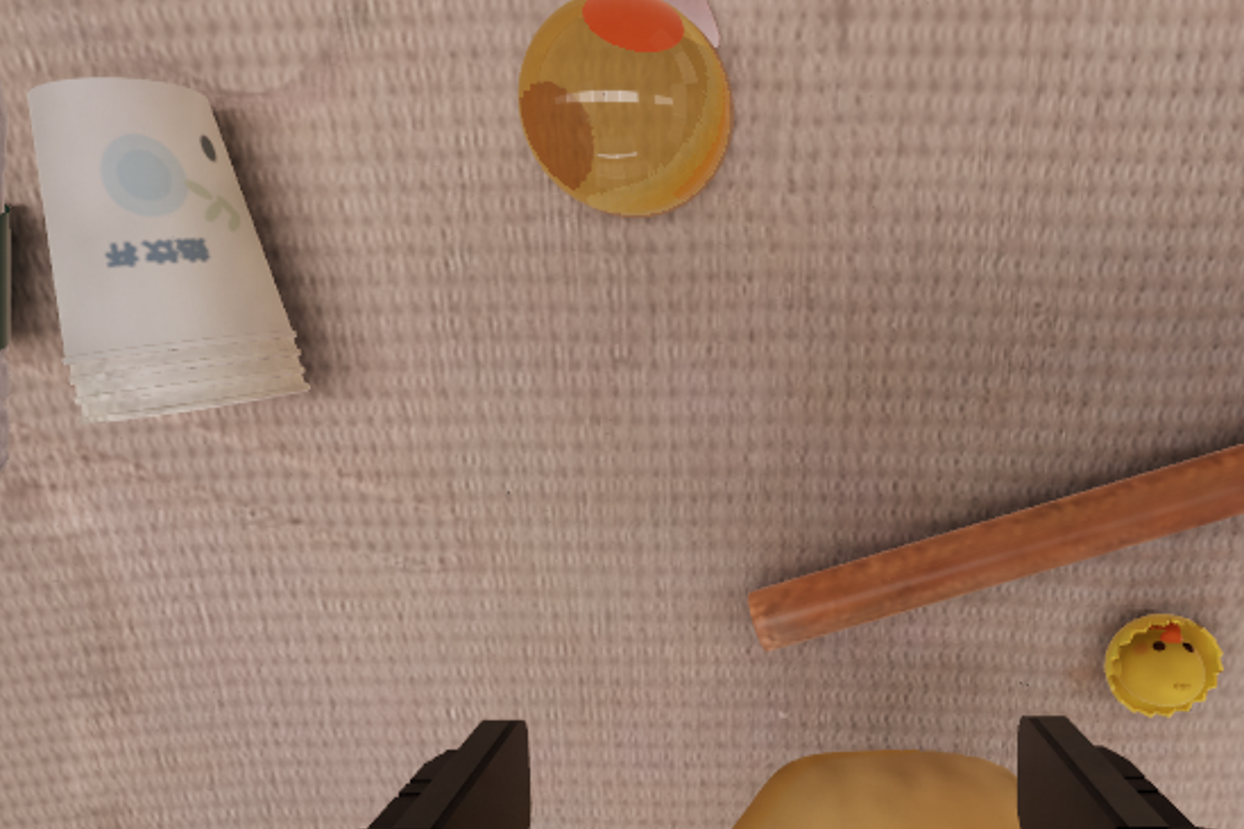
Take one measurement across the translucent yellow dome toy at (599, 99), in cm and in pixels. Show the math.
Physical size ≈ 7.1 cm
Endpoints: (520, 117), (727, 72)
Size in the image = √((727 − 520)² + (117 − 72)²) = 212 px
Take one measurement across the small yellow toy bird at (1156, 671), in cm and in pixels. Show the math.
Physical size ≈ 3.1 cm
Endpoints: (1131, 692), (1189, 645)
Size in the image = √((1189 − 1131)² + (692 − 645)²) = 75 px
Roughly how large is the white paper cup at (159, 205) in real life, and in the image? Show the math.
Physical size ≈ 8.7 cm
Endpoints: (143, 79), (179, 348)
Size in the image = √((179 − 143)² + (348 − 79)²) = 271 px
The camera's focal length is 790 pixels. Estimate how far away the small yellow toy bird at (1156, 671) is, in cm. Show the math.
Depth = focal length × physical size / size in the image = 790 × 3.1 / 75 = 32.7 cm
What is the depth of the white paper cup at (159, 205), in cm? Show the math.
Depth = focal length × physical size / size in the image = 790 × 8.7 / 271 = 25.4 cm
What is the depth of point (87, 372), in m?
0.26
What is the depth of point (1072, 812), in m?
0.11
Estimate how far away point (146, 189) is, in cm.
25.3
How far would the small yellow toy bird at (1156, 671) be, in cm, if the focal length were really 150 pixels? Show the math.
Depth = focal length × physical size / size in the image = 150 × 3.1 / 75 = 6.2 cm
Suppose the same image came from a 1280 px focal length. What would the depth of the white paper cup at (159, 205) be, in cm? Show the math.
Depth = focal length × physical size / size in the image = 1280 × 8.7 / 271 = 41.1 cm
